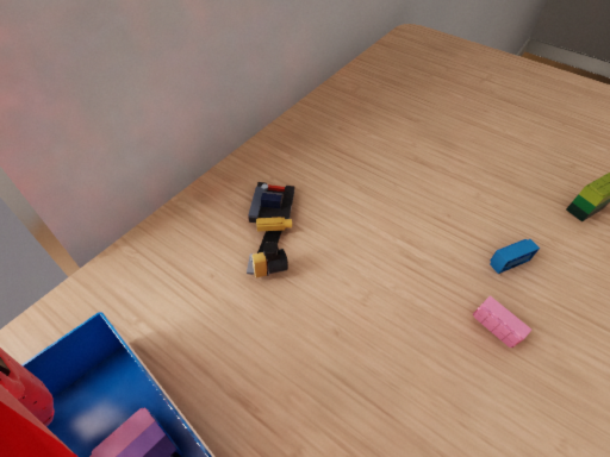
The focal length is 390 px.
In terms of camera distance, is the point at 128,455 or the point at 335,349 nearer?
the point at 128,455

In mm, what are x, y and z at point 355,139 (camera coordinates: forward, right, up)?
(381, 50, 87)

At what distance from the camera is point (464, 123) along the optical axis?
1.324 feet

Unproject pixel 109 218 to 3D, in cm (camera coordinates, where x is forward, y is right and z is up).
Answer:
(28.3, -14.3, 0.7)

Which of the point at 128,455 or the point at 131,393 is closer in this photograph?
the point at 128,455

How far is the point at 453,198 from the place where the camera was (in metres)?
0.336

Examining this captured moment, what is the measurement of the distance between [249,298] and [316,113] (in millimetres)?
223

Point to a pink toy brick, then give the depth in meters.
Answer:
(509, 321), 0.247 meters

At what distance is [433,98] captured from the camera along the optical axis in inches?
16.96

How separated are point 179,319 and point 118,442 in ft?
0.258

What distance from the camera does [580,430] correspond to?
0.223 metres

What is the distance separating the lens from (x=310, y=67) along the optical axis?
0.409 m

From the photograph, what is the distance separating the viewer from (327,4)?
1.245ft

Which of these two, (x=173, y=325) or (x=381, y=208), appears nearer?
(x=173, y=325)

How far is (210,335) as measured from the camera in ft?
0.828

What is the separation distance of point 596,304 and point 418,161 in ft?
0.582

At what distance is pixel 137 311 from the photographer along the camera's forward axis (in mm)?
261

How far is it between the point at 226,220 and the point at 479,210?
0.692ft

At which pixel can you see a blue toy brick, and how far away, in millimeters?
(503, 264), 280 millimeters
